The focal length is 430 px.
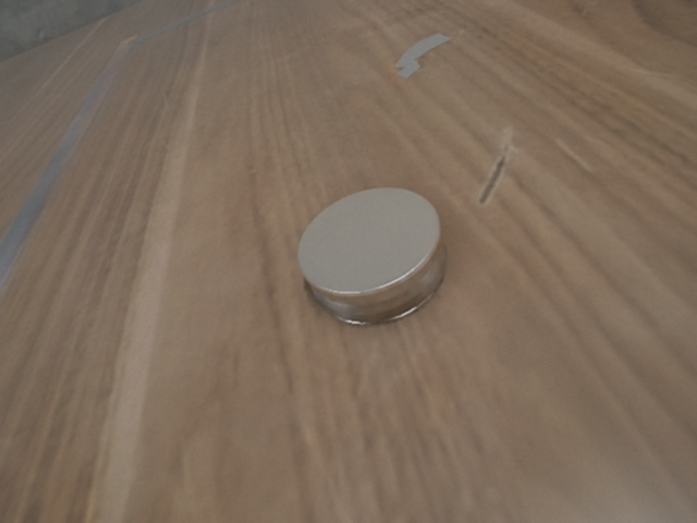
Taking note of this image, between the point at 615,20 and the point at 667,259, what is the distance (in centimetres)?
12.7

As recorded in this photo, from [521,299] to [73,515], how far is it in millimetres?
112

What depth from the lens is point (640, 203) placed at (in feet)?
0.348

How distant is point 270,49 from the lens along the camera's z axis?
0.901 feet

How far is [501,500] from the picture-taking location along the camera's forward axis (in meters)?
0.073

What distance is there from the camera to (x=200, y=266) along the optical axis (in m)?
0.143

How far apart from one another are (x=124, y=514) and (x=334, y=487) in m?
0.048

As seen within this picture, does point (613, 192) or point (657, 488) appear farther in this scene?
point (613, 192)

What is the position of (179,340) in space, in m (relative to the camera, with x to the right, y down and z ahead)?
(-0.049, 0.023, 0.122)

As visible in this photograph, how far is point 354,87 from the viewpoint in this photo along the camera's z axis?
0.199 metres

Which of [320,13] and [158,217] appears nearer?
[158,217]

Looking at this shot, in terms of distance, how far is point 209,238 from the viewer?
15.2cm

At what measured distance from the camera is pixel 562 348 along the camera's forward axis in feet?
0.287

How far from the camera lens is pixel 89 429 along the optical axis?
0.110 m

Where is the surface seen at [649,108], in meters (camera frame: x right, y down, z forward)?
(0.090, -0.046, 0.128)

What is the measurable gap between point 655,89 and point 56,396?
0.202m

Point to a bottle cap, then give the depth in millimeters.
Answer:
(363, 252), 105 millimeters

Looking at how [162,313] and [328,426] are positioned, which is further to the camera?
[162,313]
